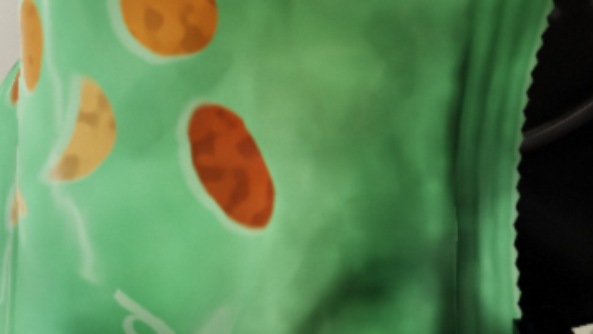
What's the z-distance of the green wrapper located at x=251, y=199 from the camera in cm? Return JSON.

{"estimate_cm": 10.2}

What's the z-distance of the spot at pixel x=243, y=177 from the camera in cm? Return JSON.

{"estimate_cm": 10.2}

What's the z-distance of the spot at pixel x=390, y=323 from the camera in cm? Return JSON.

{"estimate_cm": 11.2}

